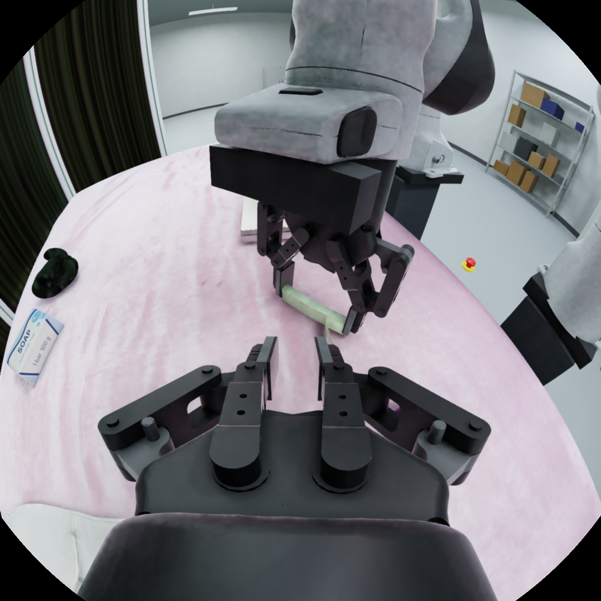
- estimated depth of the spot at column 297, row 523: 21 mm
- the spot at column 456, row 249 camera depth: 1547 mm
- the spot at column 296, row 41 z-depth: 93 mm
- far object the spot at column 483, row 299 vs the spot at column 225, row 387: the spot at column 483, row 299
